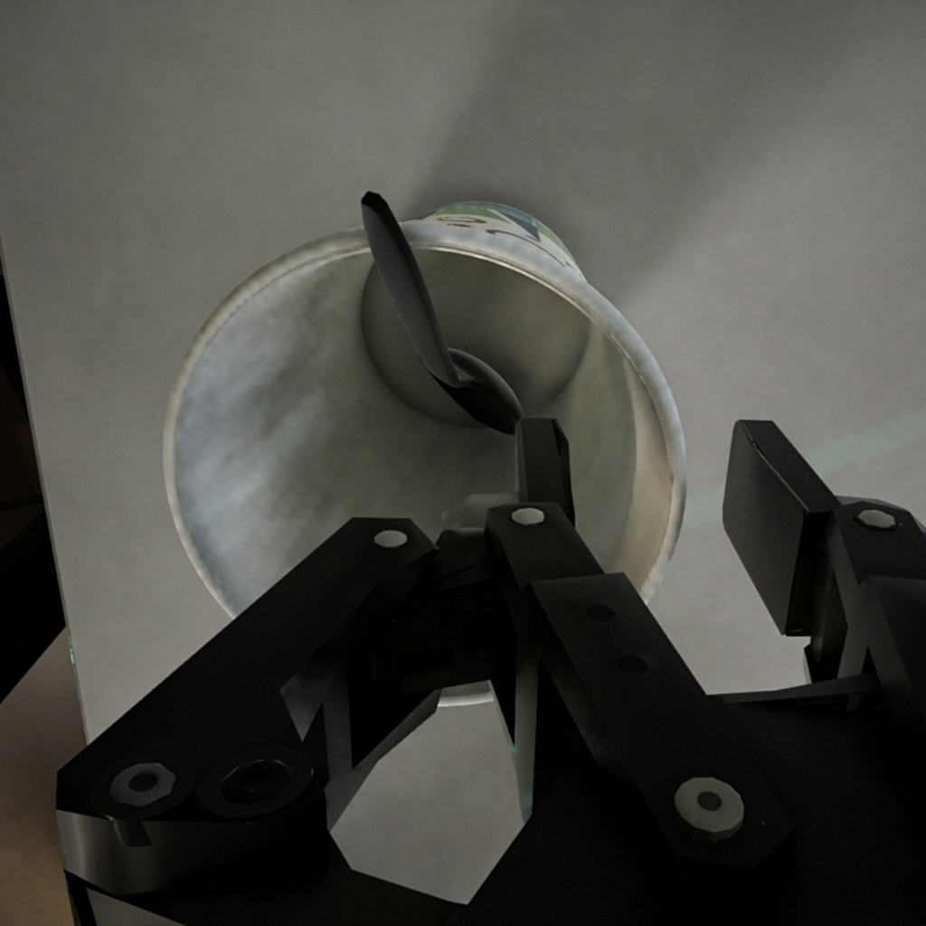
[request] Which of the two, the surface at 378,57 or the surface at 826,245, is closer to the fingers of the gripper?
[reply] Pretty sure it's the surface at 826,245.
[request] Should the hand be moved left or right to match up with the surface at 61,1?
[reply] Left for the surface at 61,1.
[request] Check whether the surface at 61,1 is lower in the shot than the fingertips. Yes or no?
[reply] No.
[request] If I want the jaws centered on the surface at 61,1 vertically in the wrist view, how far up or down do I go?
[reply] Estimate: 81mm up.
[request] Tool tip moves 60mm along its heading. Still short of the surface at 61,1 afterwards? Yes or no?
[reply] Yes
